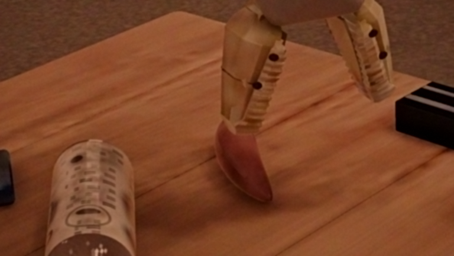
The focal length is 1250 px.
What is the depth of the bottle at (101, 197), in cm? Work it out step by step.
Actual size: about 6.3 cm
Edges: (50, 197), (134, 197)
Size in pixels = 134 - 50 = 84 px
Distance = focal length * actual size / size in pixels = 1250 * 6.3 / 84 = 93.8 cm
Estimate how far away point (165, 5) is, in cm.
280.6
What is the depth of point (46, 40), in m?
2.663
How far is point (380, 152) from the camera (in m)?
1.087
